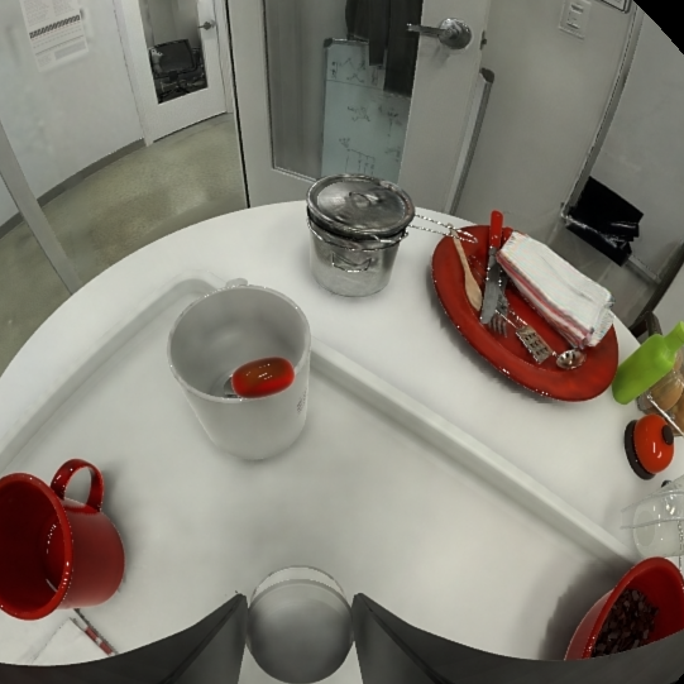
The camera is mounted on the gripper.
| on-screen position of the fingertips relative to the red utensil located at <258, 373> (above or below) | below |
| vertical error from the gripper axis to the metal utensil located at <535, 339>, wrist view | up: 1.4 in |
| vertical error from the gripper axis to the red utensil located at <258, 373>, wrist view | up: 2.9 in |
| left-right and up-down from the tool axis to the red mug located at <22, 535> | left: 8.0 in; down: 2.8 in |
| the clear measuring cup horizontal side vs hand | right |
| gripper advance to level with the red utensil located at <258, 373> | 0.8 in |
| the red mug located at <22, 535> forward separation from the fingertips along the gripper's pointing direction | 2.4 in |
